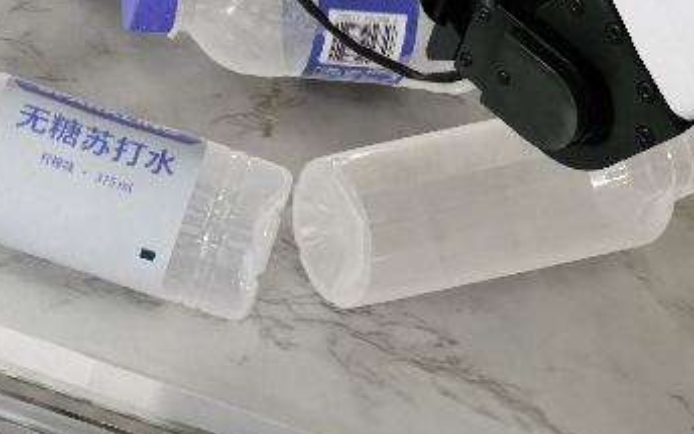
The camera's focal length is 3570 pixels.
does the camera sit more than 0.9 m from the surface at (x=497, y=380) Yes
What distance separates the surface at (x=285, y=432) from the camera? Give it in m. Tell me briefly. I'd say 1.3 m.
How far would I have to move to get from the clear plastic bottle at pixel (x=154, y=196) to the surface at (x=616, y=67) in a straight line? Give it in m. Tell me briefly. Around 0.2 m.
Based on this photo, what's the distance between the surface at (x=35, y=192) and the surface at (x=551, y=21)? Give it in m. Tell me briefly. Best guess: 0.2 m.
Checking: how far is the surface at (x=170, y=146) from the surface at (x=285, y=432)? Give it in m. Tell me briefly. Around 0.1 m.
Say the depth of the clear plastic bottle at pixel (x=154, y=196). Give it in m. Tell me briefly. Somewhere near 1.3 m.
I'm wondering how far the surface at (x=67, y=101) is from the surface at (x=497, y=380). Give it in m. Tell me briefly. Somewhere around 0.2 m.
